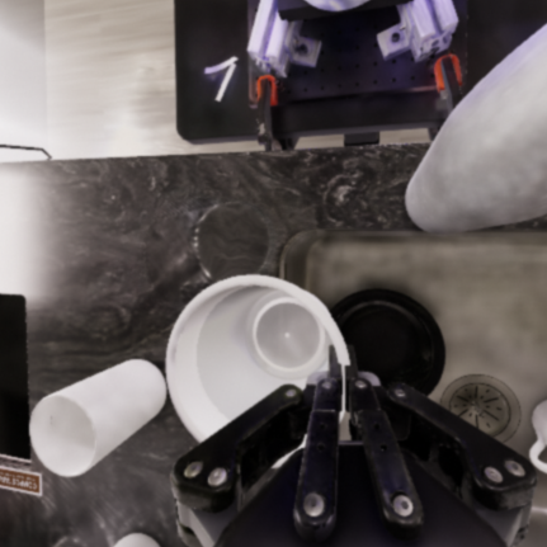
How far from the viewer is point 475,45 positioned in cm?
28.9

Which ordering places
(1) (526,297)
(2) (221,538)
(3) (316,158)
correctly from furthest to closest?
(1) (526,297)
(3) (316,158)
(2) (221,538)

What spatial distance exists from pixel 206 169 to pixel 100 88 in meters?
1.60

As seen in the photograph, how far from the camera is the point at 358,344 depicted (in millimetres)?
412

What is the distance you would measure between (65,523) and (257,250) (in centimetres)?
47.2

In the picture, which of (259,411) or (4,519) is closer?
(259,411)

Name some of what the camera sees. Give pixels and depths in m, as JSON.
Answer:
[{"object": "white mug", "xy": [108, 419], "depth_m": 0.299}]

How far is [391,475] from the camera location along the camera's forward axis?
0.08m

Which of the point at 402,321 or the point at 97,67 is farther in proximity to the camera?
the point at 97,67

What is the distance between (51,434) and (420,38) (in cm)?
59.3

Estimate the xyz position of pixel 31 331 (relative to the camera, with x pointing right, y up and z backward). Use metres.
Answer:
(-0.310, -0.073, -0.450)

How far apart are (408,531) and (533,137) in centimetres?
11.6

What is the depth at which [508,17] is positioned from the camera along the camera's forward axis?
27.0 centimetres

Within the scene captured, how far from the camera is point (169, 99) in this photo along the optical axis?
4.408ft

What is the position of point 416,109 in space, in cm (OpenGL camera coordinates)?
(21.1, 23.5, -32.6)

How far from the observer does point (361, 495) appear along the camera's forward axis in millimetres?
86

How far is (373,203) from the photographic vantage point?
0.829 ft

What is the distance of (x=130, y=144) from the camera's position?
1.45m
